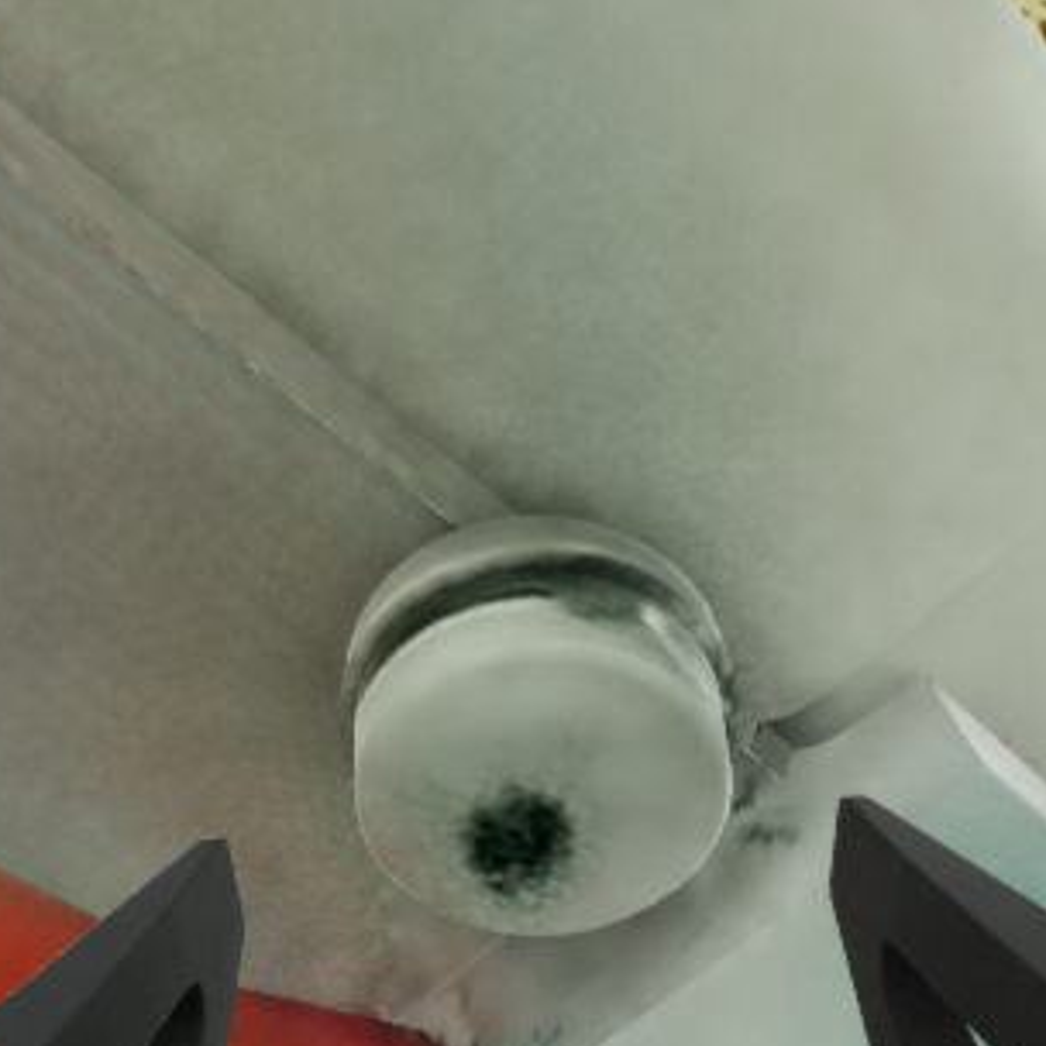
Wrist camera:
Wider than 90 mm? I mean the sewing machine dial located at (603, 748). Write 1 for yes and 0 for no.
0
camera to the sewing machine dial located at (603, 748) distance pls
approx. 115 mm
